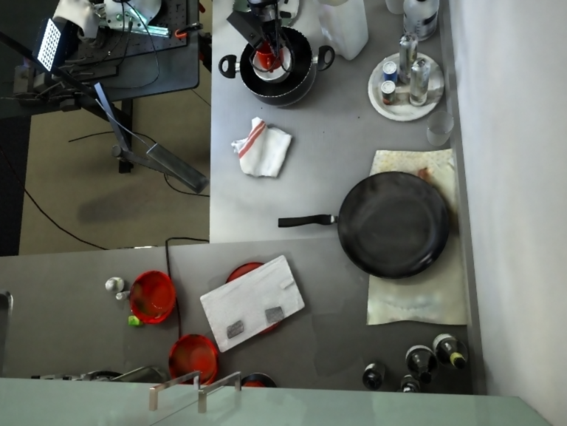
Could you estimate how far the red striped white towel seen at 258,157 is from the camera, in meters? roughly 1.45 m
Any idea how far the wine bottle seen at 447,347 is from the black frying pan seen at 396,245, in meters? roughly 0.34 m
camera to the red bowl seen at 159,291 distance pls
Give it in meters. roughly 1.48 m
